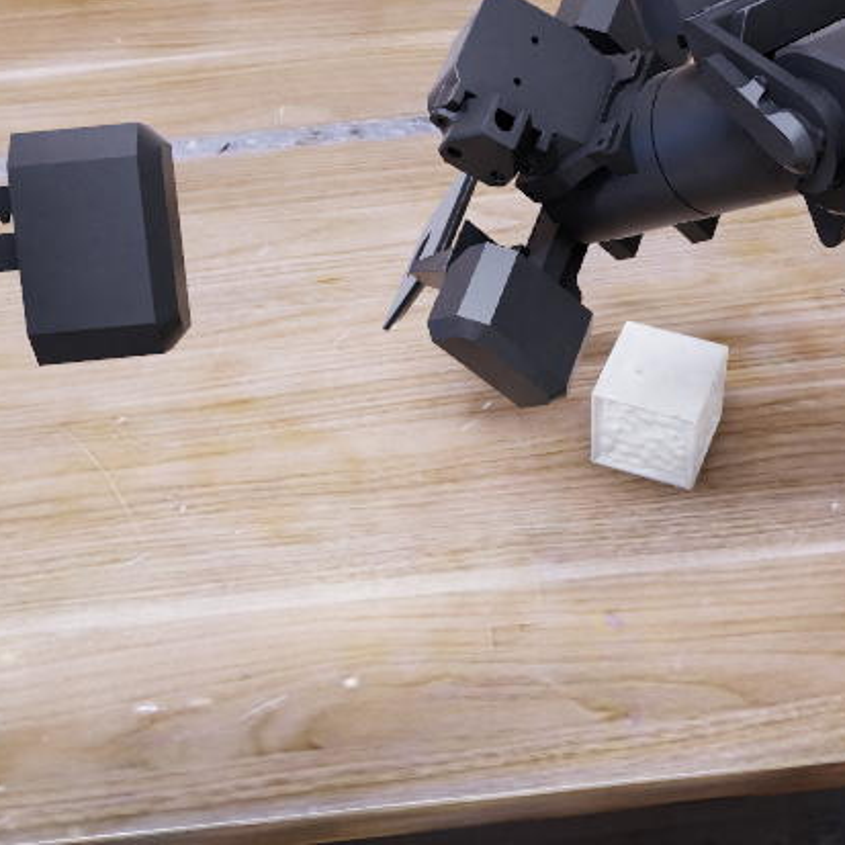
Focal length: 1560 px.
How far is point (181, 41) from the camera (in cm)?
107.1
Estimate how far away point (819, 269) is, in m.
0.891
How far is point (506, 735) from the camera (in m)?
0.693
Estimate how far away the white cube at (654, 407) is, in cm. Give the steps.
Physical span ≈ 7.4 cm
Endpoints: (636, 474), (676, 333)
Apparent span = √((676 − 636)² + (474 − 333)²) = 147 px
Distance = focal length × physical span / apparent span = 1560 × 7.4 / 147 = 78.5 cm
